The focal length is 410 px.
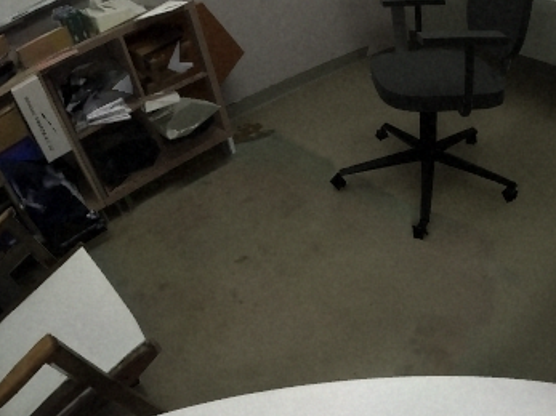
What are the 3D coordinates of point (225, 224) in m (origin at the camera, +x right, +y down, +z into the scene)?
(-0.217, 0.069, 1.680)

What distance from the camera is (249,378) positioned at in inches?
43.39

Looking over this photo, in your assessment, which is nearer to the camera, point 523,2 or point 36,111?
point 523,2

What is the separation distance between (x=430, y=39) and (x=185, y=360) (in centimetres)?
118.0

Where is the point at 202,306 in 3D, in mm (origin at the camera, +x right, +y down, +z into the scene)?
(-255, 334, 1351)

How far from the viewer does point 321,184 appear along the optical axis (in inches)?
69.83

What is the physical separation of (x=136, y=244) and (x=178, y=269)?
0.30 m

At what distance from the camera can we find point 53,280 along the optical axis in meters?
0.94

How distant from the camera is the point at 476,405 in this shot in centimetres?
25.5

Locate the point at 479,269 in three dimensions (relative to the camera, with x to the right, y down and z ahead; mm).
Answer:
(673, 194, 1247)

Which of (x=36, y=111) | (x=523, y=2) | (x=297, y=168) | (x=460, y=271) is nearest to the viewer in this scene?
(x=523, y=2)

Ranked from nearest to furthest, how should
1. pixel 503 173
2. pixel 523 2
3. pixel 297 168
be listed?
1. pixel 523 2
2. pixel 503 173
3. pixel 297 168

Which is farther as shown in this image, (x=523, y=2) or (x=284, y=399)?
(x=523, y=2)

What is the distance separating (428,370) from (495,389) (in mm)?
849

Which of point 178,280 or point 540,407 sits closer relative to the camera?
point 540,407

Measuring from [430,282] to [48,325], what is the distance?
1.12 metres

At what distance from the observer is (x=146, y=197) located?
197.4cm

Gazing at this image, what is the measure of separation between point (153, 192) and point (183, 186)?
16.5cm

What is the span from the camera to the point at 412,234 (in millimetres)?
1436

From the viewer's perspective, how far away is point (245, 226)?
5.401 ft

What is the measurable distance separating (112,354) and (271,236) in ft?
2.99

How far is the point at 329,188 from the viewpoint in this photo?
5.725 feet

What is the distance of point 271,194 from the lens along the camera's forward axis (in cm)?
178.6
